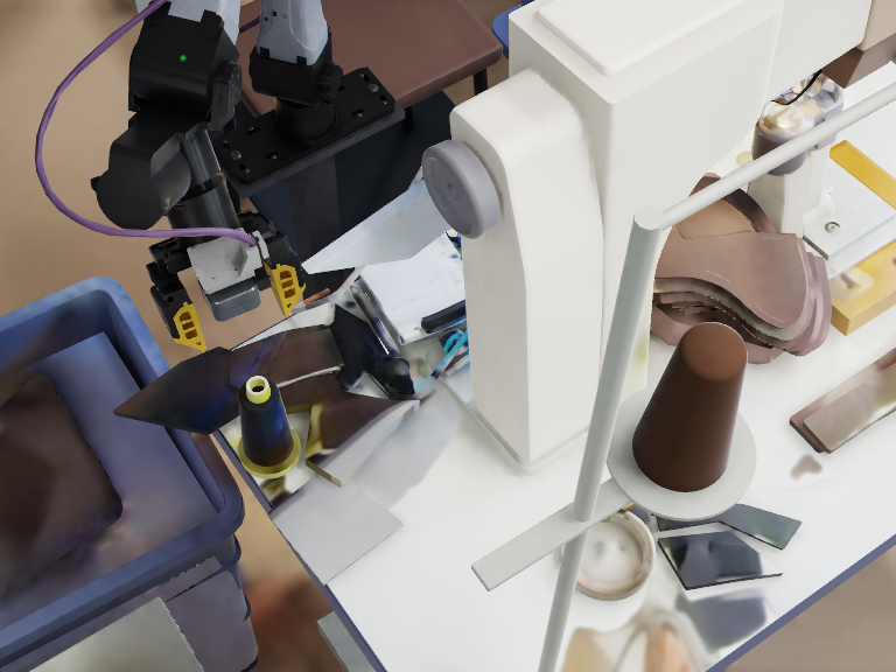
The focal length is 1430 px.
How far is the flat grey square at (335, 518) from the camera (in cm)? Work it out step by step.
Actual span ≈ 8.7 cm
Endpoints: (296, 550), (367, 493)
Span in the image = √((367 - 296)² + (550 - 493)²) = 91 px
Depth = focal length · actual span / span in the image = 1430 · 8.7 / 91 = 136.7 cm
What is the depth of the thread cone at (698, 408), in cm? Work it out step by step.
Actual span ≈ 5.4 cm
Endpoints: (656, 387), (734, 426)
Span in the image = √((734 - 656)² + (426 - 387)²) = 87 px
Depth = focal length · actual span / span in the image = 1430 · 5.4 / 87 = 88.8 cm
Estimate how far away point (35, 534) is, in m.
1.570
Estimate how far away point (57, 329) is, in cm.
170.2
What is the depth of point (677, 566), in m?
1.322
